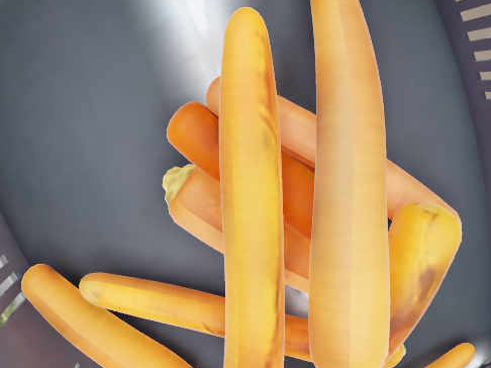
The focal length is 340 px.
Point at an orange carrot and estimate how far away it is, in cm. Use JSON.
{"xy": [264, 284], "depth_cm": 14.8}
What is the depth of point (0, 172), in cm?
18.2
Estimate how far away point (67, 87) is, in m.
0.18
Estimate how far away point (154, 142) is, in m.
0.19
